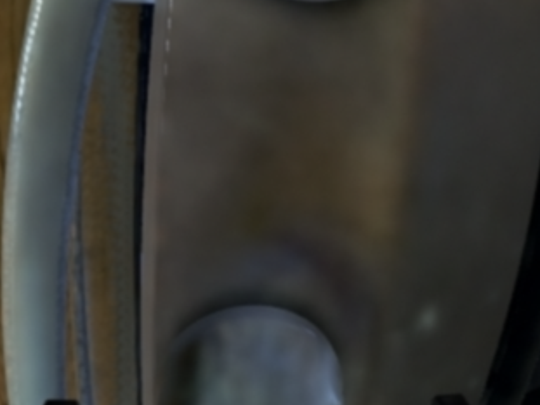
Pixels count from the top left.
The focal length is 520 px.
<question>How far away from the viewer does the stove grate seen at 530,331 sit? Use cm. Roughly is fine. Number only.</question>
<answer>14</answer>
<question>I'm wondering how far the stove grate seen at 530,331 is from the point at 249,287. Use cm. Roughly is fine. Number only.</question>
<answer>9</answer>
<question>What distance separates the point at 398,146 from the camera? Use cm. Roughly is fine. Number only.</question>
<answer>12</answer>
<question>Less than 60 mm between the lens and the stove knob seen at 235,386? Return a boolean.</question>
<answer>false</answer>
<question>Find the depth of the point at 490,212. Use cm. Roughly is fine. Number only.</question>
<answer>13</answer>
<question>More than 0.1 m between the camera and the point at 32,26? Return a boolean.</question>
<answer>true</answer>
